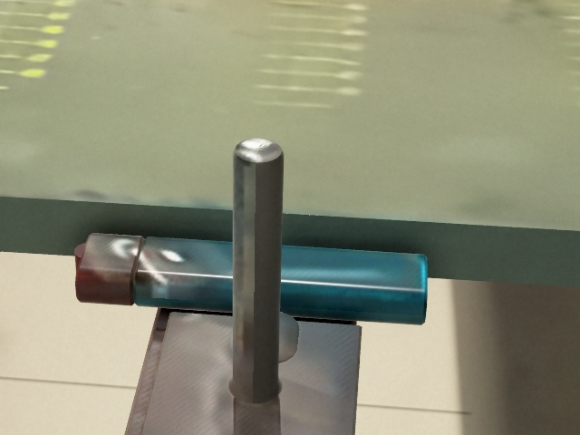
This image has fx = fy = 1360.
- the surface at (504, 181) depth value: 0.377 m.
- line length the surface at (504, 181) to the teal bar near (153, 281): 0.102 m.
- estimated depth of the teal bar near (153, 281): 0.348 m.
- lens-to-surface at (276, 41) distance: 0.441 m.
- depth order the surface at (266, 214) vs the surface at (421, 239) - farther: The surface at (421, 239).
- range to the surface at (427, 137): 0.395 m.
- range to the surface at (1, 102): 0.404 m.
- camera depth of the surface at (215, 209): 0.362 m.
